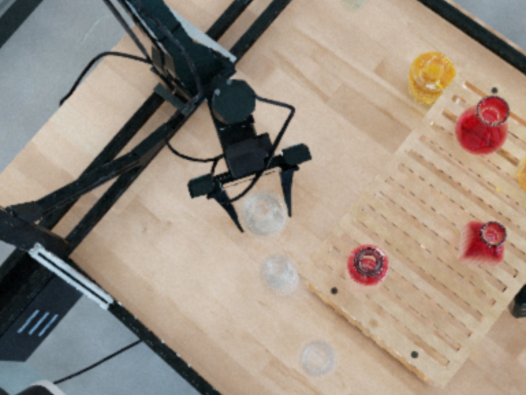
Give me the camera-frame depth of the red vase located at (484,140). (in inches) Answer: 41.9 inches
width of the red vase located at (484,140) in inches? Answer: 2.7 inches
